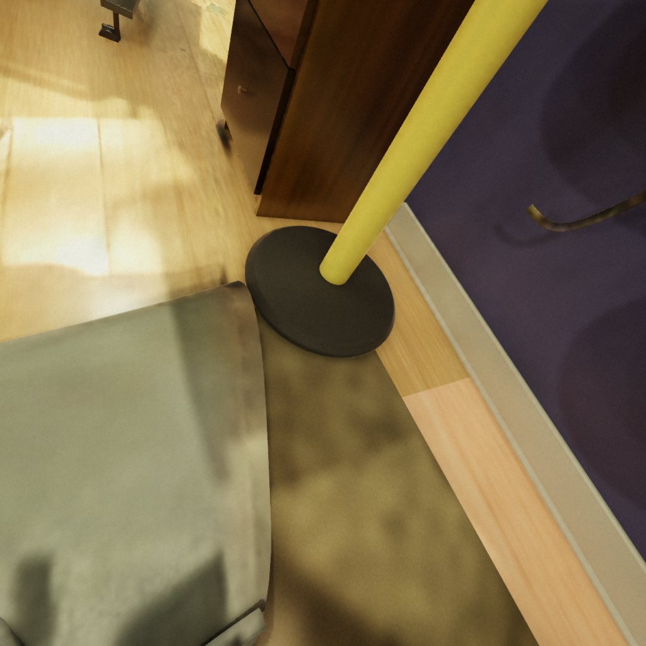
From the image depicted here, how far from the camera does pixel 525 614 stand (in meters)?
0.496

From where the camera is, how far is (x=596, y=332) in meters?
0.544

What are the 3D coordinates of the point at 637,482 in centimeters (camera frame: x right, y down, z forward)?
(51.1, 25.9, 51.7)

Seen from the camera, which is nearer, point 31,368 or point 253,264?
point 31,368

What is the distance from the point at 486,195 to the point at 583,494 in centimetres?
60.5

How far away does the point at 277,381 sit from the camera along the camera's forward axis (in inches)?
20.99

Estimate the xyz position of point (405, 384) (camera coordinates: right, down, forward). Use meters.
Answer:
(0.169, 0.126, 0.652)

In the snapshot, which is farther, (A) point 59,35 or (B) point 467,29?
(A) point 59,35

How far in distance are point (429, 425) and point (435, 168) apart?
60.9 centimetres

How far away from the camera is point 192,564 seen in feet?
1.000

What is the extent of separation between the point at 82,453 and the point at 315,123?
62.6cm

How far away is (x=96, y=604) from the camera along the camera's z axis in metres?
0.268

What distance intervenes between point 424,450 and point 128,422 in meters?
0.475

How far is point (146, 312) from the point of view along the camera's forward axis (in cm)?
45.7

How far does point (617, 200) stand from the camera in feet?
1.656

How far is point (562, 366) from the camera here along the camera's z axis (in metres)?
0.592

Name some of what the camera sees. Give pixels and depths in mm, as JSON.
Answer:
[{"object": "barrier post", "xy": [330, 294], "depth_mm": 626}]

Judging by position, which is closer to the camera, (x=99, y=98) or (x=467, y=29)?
(x=467, y=29)
